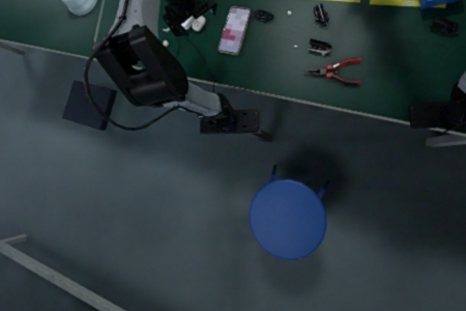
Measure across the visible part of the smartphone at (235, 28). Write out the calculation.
Real size ≈ 17.3 cm
Edges: (227, 53), (242, 7)
Size in the image = sqrt((242 - 227)^2 + (53 - 7)^2) = 48 px
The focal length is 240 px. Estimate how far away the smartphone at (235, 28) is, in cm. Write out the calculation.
Depth = focal length * real size / size in the image = 240 * 17.3 / 48 = 86.5 cm
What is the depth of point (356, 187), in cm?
133.3
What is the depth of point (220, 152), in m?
1.564
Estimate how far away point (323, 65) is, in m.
0.739
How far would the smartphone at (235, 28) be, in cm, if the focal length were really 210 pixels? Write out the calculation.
Depth = focal length * real size / size in the image = 210 * 17.3 / 48 = 75.7 cm
